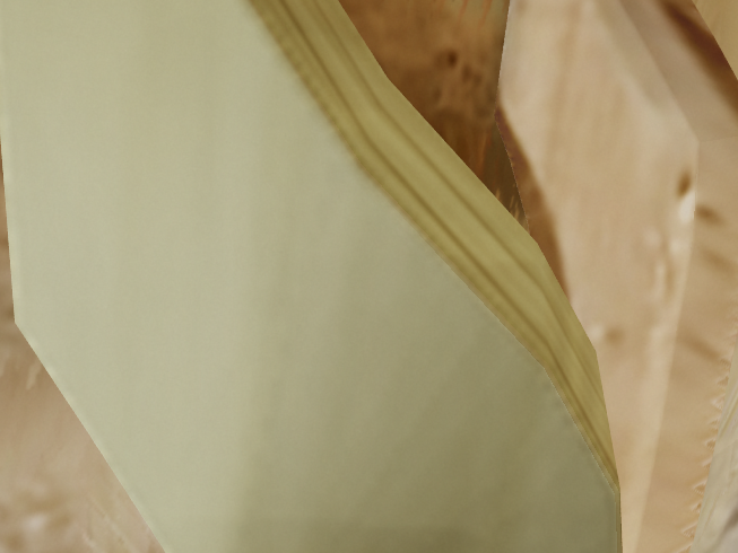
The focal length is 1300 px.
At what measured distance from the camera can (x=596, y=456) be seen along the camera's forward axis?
0.248 feet

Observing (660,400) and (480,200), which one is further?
(660,400)

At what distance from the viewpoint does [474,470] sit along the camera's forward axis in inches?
3.01

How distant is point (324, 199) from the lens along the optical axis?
71 mm

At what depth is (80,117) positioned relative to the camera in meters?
0.07

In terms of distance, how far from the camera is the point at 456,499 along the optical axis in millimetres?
77

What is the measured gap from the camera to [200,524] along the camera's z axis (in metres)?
0.08

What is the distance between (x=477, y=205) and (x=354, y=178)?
1.6cm

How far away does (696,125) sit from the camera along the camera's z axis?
0.18m

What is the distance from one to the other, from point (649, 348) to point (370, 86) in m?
0.12

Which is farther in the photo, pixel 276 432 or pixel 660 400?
pixel 660 400

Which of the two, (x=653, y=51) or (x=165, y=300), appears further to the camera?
(x=653, y=51)

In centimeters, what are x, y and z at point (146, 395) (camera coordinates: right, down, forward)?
(-1.3, 0.7, 7.6)

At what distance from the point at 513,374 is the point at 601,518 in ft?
0.04

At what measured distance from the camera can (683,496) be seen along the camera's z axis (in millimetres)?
204

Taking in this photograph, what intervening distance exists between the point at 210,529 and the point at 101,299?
1.6cm

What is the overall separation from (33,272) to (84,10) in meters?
0.01

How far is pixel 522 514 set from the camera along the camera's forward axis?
0.253ft

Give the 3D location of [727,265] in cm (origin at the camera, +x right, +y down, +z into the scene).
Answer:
(5.3, -0.2, 19.3)

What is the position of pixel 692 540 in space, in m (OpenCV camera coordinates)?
(0.053, 0.043, 0.212)
